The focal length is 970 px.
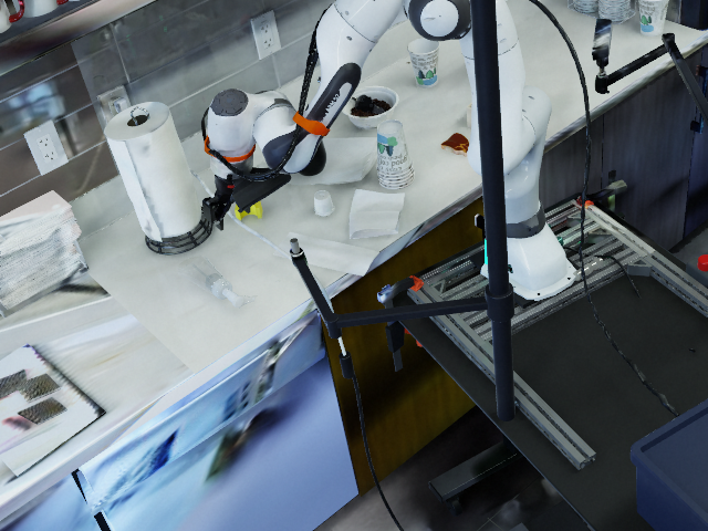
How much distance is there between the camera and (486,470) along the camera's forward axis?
102.63 inches

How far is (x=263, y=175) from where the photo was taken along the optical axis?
1.838m

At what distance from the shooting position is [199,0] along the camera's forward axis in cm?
231.7

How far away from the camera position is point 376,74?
2781 millimetres

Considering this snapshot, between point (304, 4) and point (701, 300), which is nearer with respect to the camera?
point (701, 300)

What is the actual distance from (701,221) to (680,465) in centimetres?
184.2

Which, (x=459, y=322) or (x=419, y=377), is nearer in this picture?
(x=459, y=322)

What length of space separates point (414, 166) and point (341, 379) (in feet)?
1.828

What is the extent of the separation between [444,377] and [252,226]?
693mm

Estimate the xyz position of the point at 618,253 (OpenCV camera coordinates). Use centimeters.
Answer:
(58.8, -2.6, 216.3)

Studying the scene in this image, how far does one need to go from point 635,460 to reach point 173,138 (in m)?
1.182

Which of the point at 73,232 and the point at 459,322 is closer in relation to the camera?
the point at 459,322

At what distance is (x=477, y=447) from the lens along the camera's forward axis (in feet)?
9.223

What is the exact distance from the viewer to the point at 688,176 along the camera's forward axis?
3037 millimetres

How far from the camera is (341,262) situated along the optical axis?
2.170m

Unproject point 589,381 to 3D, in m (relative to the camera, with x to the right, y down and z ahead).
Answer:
(0.470, 0.231, 1.947)

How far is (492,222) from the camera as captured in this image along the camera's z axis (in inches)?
62.02
